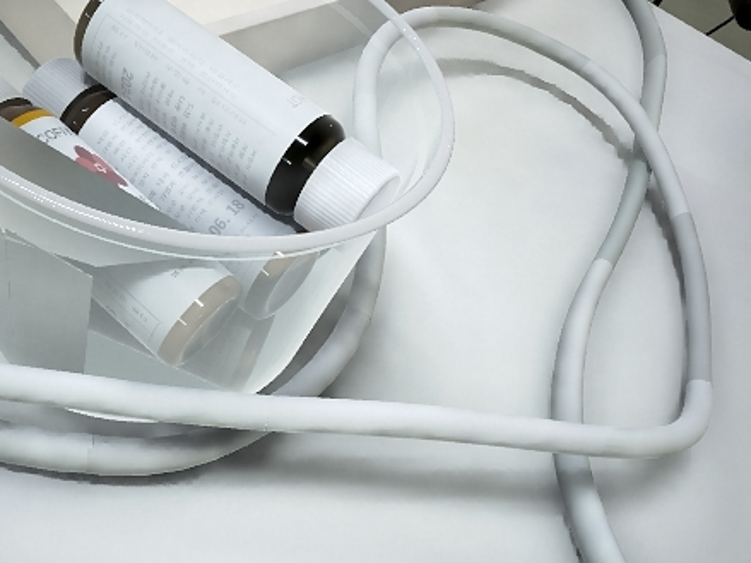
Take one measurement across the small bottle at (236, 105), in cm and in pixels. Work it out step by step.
Actual size ≈ 2.3 cm
Opposite edges: (200, 156), (264, 68)
Size in the image = √((264 − 200)² + (156 − 68)²) = 109 px
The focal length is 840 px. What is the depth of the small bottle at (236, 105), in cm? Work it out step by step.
Distance from the camera = focal length × actual size / size in the image = 840 × 2.3 / 109 = 17.7 cm
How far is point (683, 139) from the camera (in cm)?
35.8
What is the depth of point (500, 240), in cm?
28.0
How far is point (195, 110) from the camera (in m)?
0.178
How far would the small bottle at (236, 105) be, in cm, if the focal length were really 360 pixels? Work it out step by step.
Distance from the camera = focal length × actual size / size in the image = 360 × 2.3 / 109 = 7.6 cm
